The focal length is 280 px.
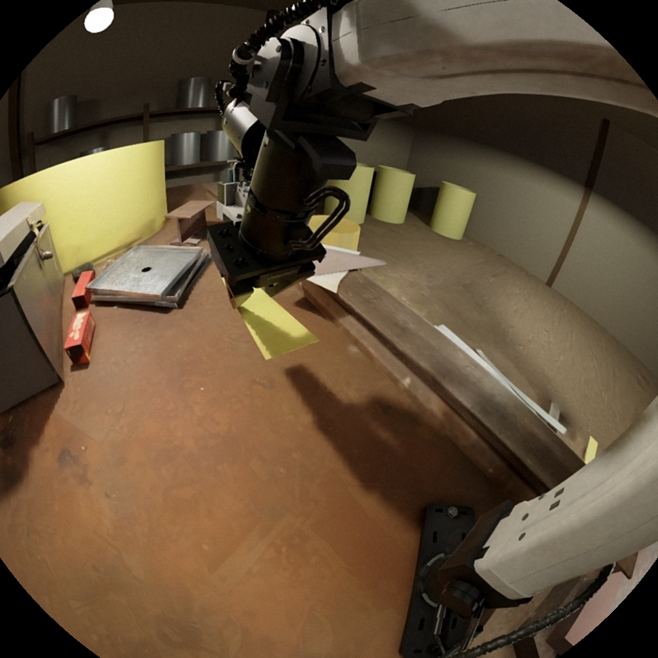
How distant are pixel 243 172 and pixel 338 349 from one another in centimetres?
32.8

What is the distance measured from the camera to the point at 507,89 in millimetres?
67

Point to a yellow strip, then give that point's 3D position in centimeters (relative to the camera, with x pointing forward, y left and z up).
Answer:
[286,335], at (28.5, 4.4, -0.6)

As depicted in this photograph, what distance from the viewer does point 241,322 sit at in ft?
1.662

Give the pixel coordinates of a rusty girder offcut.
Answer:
(186, 229)

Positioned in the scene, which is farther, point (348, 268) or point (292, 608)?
point (348, 268)

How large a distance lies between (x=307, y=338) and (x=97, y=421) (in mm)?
341

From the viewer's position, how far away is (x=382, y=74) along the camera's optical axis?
3.14 inches

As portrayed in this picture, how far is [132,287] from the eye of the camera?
49.8 centimetres

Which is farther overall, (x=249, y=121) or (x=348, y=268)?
(x=348, y=268)

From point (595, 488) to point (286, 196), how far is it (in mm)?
246

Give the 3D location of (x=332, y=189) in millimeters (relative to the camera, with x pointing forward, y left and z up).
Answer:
(152, -2, 85)

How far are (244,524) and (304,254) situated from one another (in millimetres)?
295

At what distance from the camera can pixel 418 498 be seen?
290 mm

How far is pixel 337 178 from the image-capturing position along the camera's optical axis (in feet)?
0.517

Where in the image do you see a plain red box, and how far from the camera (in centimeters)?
(80,295), 44.2 centimeters

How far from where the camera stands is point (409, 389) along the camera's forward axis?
0.413m

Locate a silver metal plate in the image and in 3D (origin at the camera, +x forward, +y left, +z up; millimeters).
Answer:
(109,282), at (503, 519, 110)

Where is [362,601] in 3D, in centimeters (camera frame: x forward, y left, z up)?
(18.6, -3.5, -28.5)

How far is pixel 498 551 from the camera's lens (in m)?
0.105
